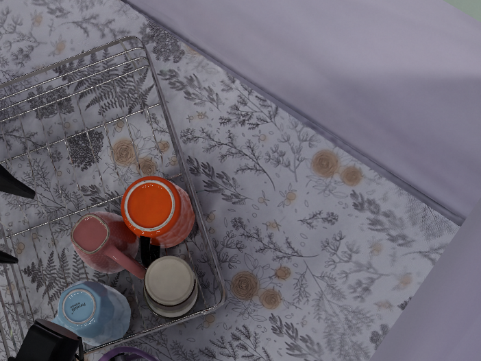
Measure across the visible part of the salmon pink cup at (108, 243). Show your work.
Physical span: about 8.5 cm
Opposite edges: (104, 273), (114, 213)
Apparent span = sqrt((114 - 104)^2 + (273 - 213)^2) = 61 px
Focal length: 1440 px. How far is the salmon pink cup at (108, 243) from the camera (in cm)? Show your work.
Distance = focal length * physical span / apparent span = 1440 * 8.5 / 61 = 200.7 cm
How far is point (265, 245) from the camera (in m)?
1.991
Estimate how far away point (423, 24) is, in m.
1.143
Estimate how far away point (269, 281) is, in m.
1.977
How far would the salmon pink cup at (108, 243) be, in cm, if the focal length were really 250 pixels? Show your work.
Distance = focal length * physical span / apparent span = 250 * 8.5 / 61 = 34.8 cm
